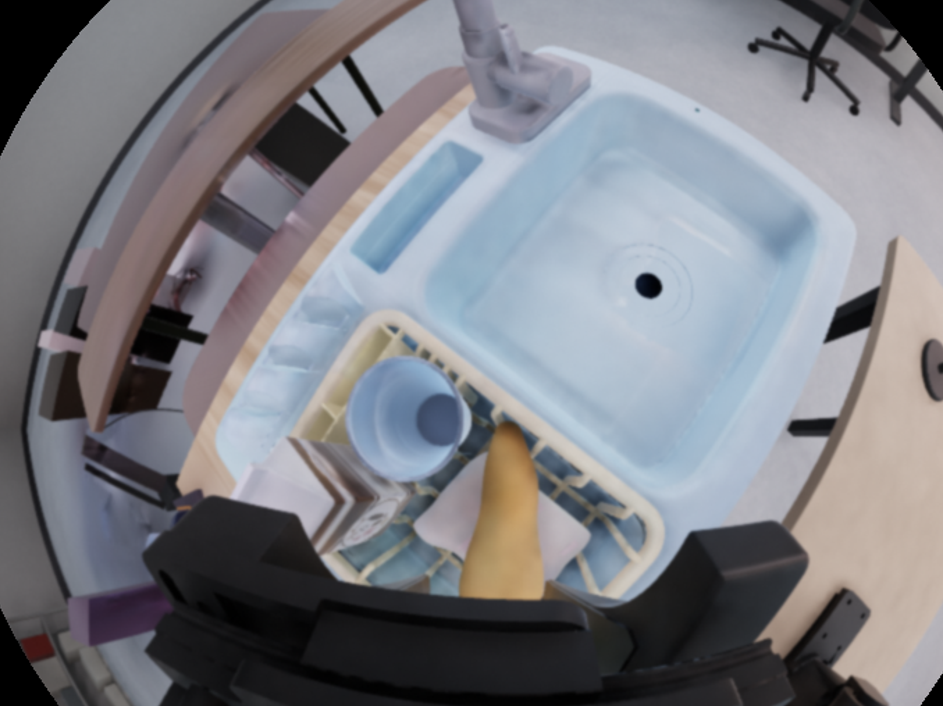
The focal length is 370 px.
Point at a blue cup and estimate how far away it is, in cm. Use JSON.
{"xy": [384, 416], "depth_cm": 17.0}
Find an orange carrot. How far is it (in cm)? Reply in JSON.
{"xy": [509, 552], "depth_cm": 15.8}
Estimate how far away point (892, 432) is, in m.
0.211
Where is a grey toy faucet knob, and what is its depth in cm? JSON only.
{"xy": [526, 79], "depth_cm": 14.2}
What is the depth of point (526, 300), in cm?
23.4
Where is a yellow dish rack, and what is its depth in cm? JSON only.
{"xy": [366, 341], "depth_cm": 18.7}
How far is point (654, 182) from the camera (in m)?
0.227
